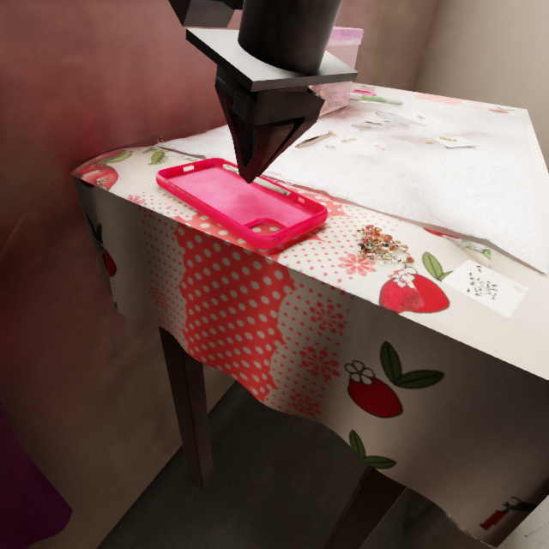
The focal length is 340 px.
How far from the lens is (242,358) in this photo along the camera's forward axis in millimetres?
307

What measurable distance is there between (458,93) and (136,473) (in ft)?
6.028

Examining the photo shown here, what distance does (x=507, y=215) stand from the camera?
306 mm

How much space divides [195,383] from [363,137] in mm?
450

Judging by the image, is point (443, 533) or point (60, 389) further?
point (443, 533)

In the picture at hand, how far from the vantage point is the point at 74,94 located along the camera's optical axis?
0.329m

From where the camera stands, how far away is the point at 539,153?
1.606ft

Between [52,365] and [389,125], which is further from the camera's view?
[389,125]

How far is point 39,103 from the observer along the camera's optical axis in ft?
1.004

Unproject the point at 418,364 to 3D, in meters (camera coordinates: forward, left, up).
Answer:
(0.208, -0.089, -0.056)

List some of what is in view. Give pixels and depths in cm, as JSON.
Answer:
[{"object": "white rectangular card", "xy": [506, 290], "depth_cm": 21.8}, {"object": "pink box lid", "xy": [340, 30], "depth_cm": 49.4}, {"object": "tangled beaded chain", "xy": [358, 247], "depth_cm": 24.0}]

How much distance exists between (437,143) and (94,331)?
0.546 metres

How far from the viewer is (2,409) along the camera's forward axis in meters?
0.360

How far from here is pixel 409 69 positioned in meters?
1.414

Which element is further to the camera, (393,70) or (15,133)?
(393,70)

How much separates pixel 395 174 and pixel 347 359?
0.229m

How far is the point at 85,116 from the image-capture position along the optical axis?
1.133 ft

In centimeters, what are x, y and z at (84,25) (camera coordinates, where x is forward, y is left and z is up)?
(31.4, 17.7, 23.3)
